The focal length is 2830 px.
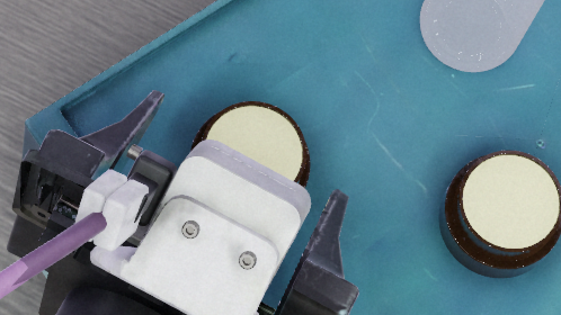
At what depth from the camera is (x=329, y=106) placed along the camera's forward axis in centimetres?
109.5

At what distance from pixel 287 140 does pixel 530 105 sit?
0.105 metres

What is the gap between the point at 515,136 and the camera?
1100 millimetres

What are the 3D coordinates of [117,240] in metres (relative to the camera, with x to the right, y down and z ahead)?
(-0.050, 0.025, 0.864)

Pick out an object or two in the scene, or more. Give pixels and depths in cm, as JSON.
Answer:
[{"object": "cosmetic jar", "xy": [495, 225], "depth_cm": 105.9}]

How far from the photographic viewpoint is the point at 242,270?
0.880m

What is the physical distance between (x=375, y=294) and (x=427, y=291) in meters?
0.020

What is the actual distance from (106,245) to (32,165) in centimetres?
8.7

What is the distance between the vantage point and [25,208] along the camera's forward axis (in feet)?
3.208

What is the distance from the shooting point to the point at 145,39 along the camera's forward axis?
1.266 metres

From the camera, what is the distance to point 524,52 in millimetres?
1111

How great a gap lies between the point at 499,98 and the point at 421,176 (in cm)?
4.5

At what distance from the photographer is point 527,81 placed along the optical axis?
110.7 centimetres

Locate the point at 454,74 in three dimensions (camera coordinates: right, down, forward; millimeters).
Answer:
(68, -32, 1105)

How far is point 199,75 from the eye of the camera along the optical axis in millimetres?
1093
